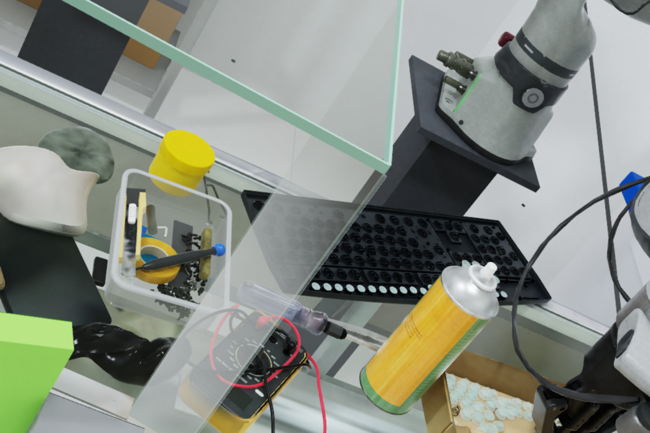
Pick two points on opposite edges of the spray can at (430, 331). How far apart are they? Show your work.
Physical span ≈ 6.2 cm
Endpoints: (409, 312), (458, 355)
Span in pixels = sqrt((458 - 409)^2 + (355 - 312)^2) = 65 px
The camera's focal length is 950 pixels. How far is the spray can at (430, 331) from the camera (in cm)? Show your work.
Distance from the camera = focal length * physical span / span in pixels = 950 * 6.2 / 65 = 90.6 cm
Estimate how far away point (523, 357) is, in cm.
98.6
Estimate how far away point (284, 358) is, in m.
0.878
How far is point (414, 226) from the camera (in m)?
1.216
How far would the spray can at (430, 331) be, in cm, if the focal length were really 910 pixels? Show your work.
Distance from the camera = focal length * physical span / span in pixels = 910 * 6.2 / 65 = 86.8 cm
